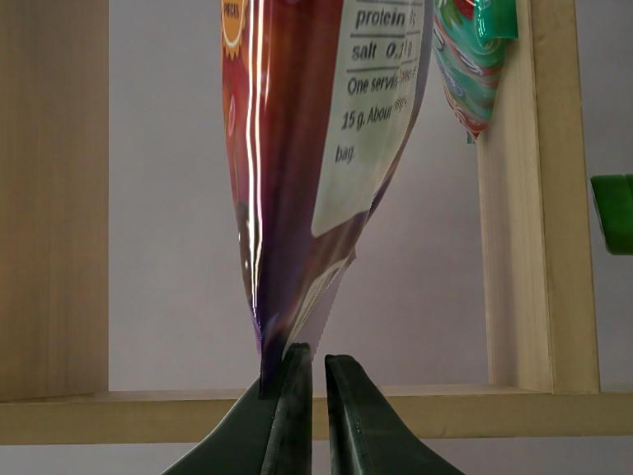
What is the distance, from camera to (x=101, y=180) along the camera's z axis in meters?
0.533

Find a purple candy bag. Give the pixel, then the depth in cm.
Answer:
(360, 73), 12.2 cm

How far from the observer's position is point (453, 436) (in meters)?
0.325

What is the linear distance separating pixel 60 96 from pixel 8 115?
71mm

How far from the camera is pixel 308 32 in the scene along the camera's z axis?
0.113m

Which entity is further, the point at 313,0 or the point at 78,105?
the point at 78,105

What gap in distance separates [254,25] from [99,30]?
1.461 feet

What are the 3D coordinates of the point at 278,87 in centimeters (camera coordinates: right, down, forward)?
(-0.4, -1.7, 11.4)

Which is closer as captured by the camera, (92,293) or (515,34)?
(515,34)

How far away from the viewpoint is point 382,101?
0.434ft

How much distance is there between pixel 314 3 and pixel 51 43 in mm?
368

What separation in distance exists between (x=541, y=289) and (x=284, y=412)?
23.6 cm

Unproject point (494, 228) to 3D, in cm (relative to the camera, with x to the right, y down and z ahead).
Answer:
(8.3, -0.4, 46.8)

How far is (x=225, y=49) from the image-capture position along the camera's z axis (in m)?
0.131

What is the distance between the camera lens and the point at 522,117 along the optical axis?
1.193 feet

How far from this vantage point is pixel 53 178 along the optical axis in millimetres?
450

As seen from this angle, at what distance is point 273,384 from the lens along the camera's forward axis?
123mm

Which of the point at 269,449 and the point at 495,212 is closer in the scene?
the point at 269,449

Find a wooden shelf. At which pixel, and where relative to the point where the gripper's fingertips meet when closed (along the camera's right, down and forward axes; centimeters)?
[3, 152], offset (-12.3, -4.8, 24.7)
